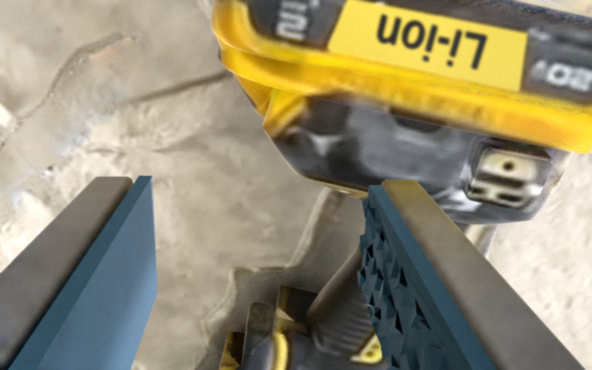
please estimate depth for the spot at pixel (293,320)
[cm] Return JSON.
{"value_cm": 21.4}
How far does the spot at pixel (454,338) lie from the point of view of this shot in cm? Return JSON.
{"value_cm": 5.1}
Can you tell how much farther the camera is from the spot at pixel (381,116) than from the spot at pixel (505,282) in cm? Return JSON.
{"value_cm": 8.7}
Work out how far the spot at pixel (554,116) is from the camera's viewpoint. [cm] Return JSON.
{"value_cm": 14.0}
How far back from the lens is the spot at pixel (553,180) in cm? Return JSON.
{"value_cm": 15.6}
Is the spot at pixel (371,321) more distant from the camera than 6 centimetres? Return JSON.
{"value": true}
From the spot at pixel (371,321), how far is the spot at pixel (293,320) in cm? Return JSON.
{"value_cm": 13.4}
